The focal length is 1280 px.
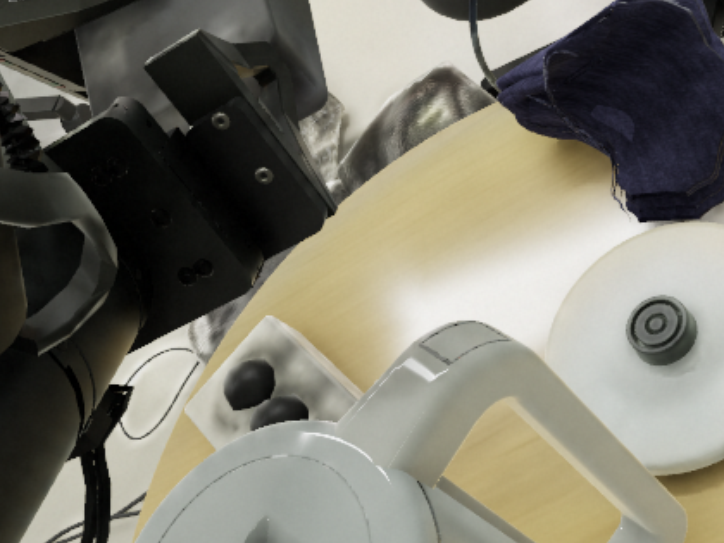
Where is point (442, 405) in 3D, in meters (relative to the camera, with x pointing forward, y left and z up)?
(0.447, -0.028, -0.047)

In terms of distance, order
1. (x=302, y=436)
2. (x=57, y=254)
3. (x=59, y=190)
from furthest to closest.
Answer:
(x=302, y=436) > (x=57, y=254) > (x=59, y=190)

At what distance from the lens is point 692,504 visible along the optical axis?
0.632 meters

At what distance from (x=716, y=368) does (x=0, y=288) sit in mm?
447

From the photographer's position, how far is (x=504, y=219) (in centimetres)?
79.7

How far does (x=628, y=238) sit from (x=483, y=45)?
1.277m

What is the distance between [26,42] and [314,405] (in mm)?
325

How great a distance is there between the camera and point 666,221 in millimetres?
727

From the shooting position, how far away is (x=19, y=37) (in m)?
0.498

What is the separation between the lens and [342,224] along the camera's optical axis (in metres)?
0.876

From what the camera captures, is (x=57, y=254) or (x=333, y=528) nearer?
(x=57, y=254)

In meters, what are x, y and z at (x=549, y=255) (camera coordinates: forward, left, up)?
(0.762, -0.112, 0.009)

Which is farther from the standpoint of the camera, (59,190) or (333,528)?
(333,528)

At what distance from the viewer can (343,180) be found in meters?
1.859

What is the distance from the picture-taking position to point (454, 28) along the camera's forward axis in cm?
201.1

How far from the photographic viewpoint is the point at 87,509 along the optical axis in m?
0.367

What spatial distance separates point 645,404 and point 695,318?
5.3cm
